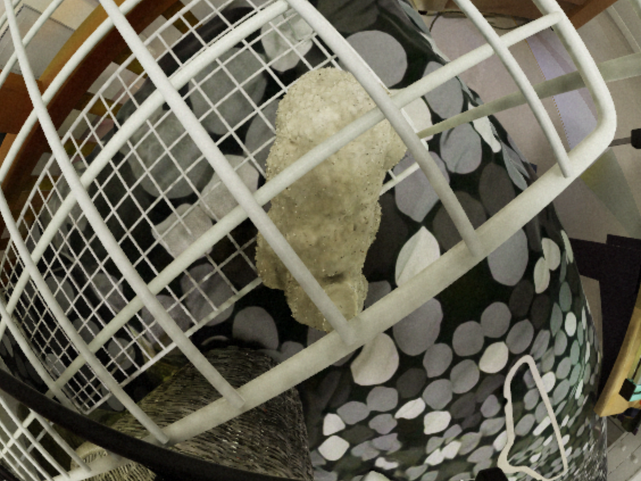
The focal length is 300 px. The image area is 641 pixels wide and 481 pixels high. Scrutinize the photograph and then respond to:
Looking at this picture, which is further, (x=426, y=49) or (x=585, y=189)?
(x=585, y=189)

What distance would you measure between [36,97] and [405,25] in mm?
507

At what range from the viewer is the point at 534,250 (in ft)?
1.255

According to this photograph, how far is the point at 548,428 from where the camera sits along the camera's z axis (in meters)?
0.381

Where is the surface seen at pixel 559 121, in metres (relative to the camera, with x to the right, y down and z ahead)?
(1.088, -0.566, 1.022)

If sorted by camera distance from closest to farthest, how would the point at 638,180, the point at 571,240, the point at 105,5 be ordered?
the point at 105,5
the point at 571,240
the point at 638,180

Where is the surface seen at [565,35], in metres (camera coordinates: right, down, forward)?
(0.058, -0.050, 0.044)

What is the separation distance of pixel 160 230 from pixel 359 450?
1.629 feet

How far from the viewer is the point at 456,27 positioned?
1.026 meters

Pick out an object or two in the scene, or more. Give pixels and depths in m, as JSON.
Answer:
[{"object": "white wire rack", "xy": [257, 110], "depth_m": 0.223}, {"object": "wire shelf", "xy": [297, 365], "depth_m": 0.054}, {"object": "white clothes hanger", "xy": [500, 461], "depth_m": 0.388}]

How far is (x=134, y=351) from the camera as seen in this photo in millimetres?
497

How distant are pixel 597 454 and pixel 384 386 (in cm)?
73.6

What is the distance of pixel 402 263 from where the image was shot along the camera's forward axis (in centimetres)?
37.8

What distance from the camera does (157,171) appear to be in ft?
1.145

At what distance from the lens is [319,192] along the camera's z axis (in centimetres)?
16.3

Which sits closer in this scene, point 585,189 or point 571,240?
point 571,240

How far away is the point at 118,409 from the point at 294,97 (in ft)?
2.283

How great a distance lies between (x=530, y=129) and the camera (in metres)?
1.046
